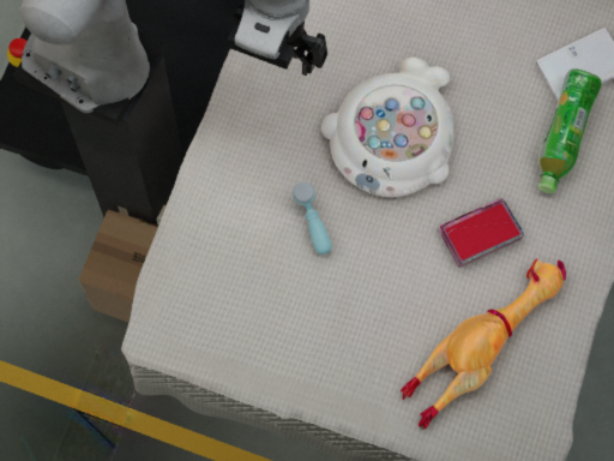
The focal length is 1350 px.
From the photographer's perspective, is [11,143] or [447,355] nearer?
[447,355]

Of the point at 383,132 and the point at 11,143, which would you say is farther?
the point at 11,143

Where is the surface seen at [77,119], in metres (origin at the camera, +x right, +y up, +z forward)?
(-0.420, 0.203, 2.467)

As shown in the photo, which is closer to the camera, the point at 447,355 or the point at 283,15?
the point at 283,15

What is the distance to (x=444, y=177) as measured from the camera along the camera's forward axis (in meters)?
2.301

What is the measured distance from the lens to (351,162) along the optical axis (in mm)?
2295

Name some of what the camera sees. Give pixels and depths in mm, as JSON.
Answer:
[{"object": "orange rubber chicken", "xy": [471, 355], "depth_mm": 2147}, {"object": "green drink bottle", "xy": [576, 85], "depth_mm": 2306}, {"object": "blue toy hammer", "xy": [304, 191], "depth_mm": 2235}, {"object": "red ink pad case", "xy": [469, 235], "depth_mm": 2264}]

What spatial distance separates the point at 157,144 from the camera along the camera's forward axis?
2604 millimetres

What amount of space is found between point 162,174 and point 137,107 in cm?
35.9

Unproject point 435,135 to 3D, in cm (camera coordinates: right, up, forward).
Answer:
(21.9, 16.2, 229.5)

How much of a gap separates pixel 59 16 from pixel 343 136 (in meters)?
0.555

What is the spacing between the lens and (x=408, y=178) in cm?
228.3

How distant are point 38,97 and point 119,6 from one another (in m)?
0.889

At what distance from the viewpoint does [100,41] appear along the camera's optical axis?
216.4 centimetres

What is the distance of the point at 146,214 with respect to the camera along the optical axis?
2801mm

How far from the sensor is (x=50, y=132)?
2.960 metres

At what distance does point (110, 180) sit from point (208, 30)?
1.709ft

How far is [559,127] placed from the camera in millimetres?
2286
